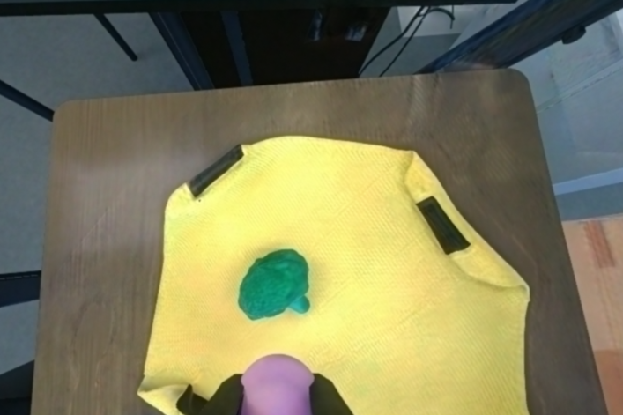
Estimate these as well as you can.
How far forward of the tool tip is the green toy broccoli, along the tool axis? 1.2 cm
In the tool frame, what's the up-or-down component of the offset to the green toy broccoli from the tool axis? up 6.0 cm
